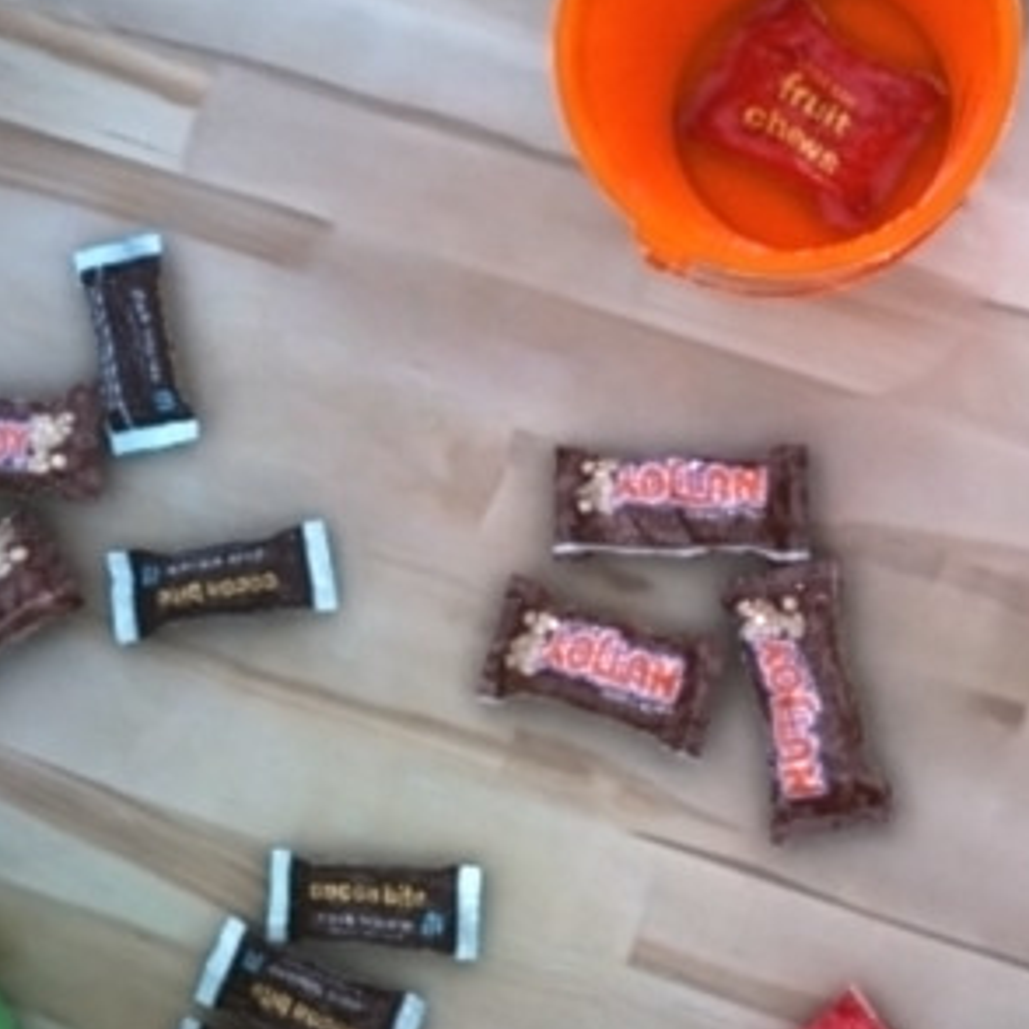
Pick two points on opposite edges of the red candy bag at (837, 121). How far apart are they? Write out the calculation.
Real span ≈ 7.9 cm
Endpoints: (725, 55), (906, 163)
Span in the image = √((906 - 725)² + (163 - 55)²) = 211 px
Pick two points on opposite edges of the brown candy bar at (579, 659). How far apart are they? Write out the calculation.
Real span ≈ 8.4 cm
Endpoints: (493, 635), (713, 698)
Span in the image = √((713 - 493)² + (698 - 635)²) = 229 px
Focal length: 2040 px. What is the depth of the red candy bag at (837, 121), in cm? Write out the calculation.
Distance from the camera = focal length × real span / span in the image = 2040 × 7.9 / 211 = 76.4 cm
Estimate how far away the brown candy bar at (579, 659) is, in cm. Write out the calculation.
Distance from the camera = focal length × real span / span in the image = 2040 × 8.4 / 229 = 74.8 cm
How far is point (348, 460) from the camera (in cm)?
77.4
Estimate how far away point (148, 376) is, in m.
0.771
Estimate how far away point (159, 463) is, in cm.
78.0
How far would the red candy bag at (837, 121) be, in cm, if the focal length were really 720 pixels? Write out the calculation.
Distance from the camera = focal length × real span / span in the image = 720 × 7.9 / 211 = 27.0 cm
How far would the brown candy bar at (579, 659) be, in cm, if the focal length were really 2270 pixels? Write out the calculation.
Distance from the camera = focal length × real span / span in the image = 2270 × 8.4 / 229 = 83.3 cm
